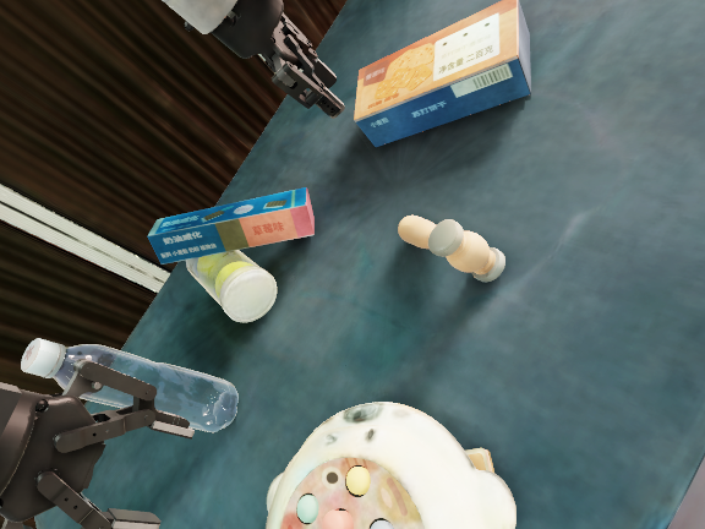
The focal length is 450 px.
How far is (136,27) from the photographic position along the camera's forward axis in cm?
87.1

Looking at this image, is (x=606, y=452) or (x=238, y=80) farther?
(x=238, y=80)

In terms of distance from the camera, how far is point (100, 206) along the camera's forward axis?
0.878 m

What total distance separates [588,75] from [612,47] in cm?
3.5

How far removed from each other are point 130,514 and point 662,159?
0.524 meters

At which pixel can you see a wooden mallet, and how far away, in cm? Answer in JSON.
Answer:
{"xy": [457, 245], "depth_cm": 38.9}

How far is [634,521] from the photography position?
305 millimetres

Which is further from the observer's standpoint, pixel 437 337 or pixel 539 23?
pixel 539 23

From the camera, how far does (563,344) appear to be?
1.237 feet

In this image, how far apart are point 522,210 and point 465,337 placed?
0.138 m

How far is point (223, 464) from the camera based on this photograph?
0.511 meters

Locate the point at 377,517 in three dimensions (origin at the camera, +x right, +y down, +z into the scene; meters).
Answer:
(0.018, 0.191, 0.332)

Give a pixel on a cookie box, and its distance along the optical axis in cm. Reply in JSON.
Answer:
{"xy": [195, 235], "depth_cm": 56.5}

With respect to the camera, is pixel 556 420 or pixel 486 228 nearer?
pixel 556 420

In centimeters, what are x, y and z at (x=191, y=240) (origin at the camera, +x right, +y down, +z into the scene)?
(-21.0, -3.1, 56.8)

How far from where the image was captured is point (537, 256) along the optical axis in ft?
1.386

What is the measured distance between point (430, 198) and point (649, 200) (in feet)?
0.671

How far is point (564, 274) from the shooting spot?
0.402m

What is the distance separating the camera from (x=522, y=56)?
488 millimetres
